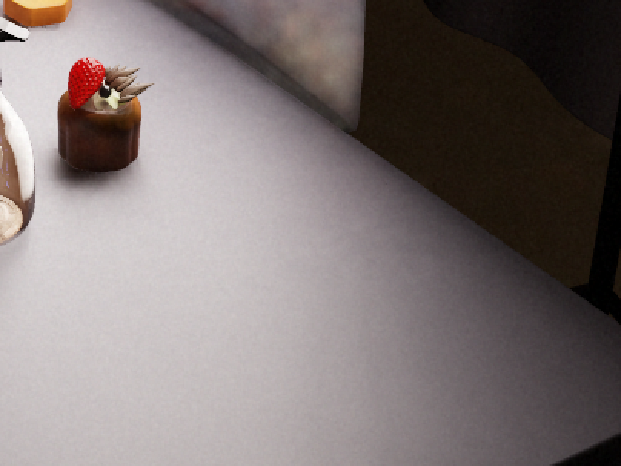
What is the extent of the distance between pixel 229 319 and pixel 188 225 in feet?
0.33

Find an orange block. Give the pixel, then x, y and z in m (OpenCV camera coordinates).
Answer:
(33, 8), at (-0.199, -0.161, 1.934)

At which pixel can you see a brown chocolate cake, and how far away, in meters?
(99,122), 1.784 meters

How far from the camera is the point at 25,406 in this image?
1.61 m

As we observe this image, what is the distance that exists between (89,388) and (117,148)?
8.82 inches

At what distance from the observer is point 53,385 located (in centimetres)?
163.1

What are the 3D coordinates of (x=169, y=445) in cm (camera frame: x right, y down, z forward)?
(-8.3, 12.5, 159.6)

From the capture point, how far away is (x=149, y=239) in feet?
5.75

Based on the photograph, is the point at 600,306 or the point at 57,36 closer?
the point at 57,36

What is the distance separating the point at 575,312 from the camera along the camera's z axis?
172.4 centimetres

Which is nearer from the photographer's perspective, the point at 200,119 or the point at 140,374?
the point at 140,374

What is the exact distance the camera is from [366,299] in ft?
5.64

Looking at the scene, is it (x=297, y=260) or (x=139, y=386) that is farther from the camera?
(x=297, y=260)

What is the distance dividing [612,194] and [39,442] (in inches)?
39.17

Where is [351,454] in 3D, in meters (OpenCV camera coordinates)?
(0.024, 0.131, 1.601)

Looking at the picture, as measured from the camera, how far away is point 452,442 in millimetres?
1617

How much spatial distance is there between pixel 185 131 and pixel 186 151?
0.077 feet

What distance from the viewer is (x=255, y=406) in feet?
5.34

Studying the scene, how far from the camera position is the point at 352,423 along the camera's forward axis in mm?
1623
